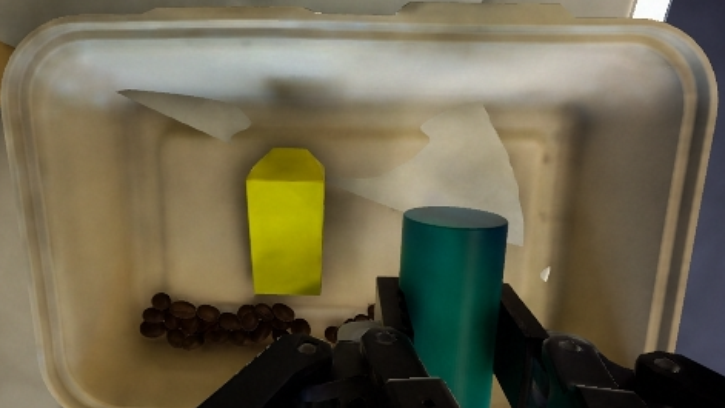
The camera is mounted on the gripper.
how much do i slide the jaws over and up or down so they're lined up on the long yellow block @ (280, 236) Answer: 5.5 cm to the left; 0.9 cm up
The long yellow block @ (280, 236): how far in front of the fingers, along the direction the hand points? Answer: ~4.2 cm
